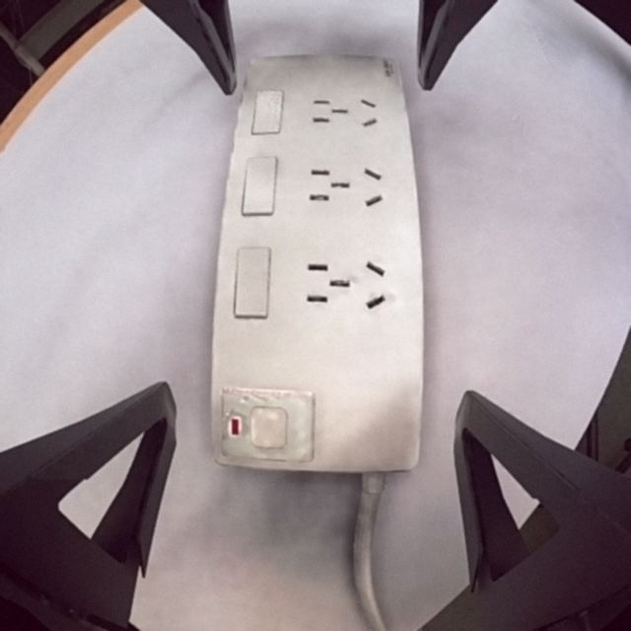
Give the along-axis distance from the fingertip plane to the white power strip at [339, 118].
9.6 cm

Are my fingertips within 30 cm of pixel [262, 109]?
yep

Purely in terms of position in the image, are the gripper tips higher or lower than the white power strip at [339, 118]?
lower

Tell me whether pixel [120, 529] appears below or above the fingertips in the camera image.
below

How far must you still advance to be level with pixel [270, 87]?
11.1 cm

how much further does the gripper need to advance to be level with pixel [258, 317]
4.1 cm

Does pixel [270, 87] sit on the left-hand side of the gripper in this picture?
yep

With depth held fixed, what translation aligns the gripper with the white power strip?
0.9 cm right; 8.9 cm up

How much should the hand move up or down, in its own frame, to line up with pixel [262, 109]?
9.4 cm up

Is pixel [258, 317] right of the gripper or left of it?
left

